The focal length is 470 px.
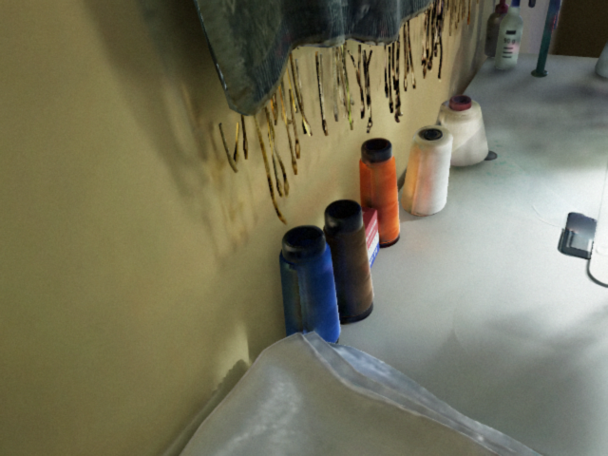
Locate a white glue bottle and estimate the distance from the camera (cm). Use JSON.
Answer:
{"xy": [508, 41], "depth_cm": 84.6}

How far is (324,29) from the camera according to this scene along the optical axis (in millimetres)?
317

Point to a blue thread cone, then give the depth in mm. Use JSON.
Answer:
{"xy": [306, 303], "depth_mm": 408}

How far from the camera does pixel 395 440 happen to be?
1.100 ft

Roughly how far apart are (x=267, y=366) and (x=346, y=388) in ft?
0.220

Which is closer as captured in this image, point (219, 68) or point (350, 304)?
point (219, 68)

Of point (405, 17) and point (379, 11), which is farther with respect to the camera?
point (405, 17)

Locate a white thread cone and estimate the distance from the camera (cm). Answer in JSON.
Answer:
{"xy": [435, 140], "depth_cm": 53.2}

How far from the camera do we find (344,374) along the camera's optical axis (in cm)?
38.6

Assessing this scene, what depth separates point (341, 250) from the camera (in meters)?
0.418

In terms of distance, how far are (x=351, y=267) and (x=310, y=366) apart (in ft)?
0.318

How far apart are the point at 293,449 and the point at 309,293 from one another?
122 millimetres

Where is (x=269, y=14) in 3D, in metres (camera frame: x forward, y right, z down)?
(0.281, -0.021, -0.127)

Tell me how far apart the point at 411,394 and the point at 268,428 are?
11.6cm

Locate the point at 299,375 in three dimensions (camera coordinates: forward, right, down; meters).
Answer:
(0.380, -0.003, 0.119)

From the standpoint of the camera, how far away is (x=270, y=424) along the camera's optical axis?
35.2 centimetres

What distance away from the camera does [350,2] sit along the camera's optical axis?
14.81 inches

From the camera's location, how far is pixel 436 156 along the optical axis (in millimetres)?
531

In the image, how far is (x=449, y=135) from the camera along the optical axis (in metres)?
0.539

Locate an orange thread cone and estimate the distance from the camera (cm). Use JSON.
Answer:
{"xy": [373, 181], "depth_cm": 50.1}

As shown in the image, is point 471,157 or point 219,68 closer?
point 219,68
